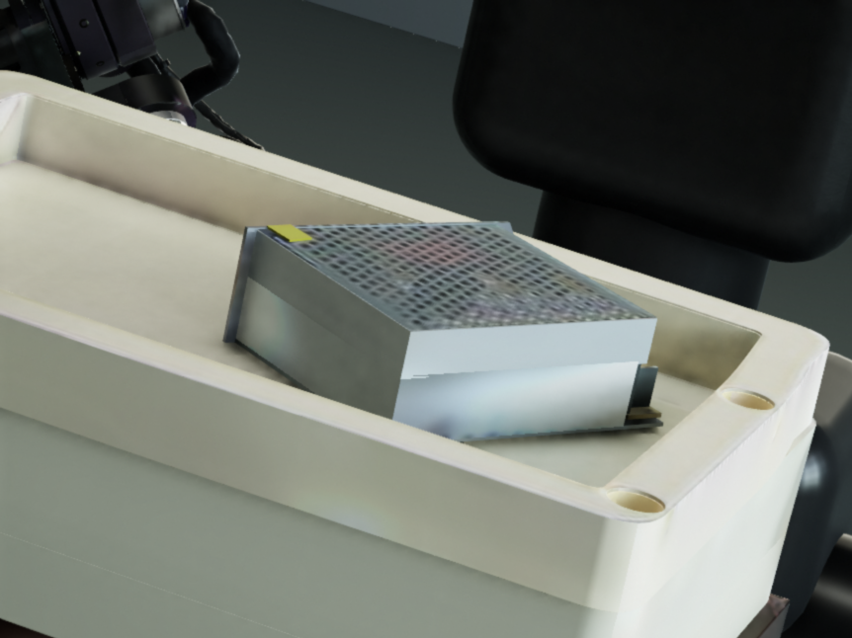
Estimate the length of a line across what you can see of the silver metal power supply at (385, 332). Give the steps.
Real span ≈ 14.7 cm
Edge pixels: (223, 335), (655, 328)
Apparent span = √((655 - 223)² + (335 - 328)²) = 432 px
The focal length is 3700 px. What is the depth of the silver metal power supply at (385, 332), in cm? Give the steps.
Distance = focal length × real span / apparent span = 3700 × 14.7 / 432 = 125.9 cm
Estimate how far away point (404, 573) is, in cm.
114.3
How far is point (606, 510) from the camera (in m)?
1.120
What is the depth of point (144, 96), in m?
1.564
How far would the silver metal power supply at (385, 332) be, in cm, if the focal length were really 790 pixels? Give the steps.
Distance = focal length × real span / apparent span = 790 × 14.7 / 432 = 26.9 cm
